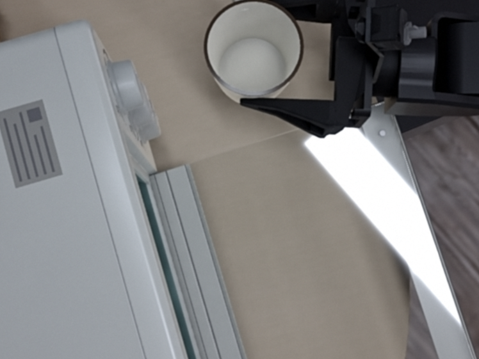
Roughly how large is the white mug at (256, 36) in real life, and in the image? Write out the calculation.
Real span ~ 8.0 cm
Endpoints: (221, 89), (279, 4)
Span in pixels = sqrt((279 - 221)**2 + (89 - 4)**2) = 103 px
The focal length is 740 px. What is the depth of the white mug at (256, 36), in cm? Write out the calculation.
Distance = focal length * real span / span in pixels = 740 * 8.0 / 103 = 57.5 cm
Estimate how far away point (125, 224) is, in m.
0.44
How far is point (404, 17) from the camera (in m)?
0.51
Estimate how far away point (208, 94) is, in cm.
73.3
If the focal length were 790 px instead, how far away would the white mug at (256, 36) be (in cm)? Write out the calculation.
Distance = focal length * real span / span in pixels = 790 * 8.0 / 103 = 61.4 cm
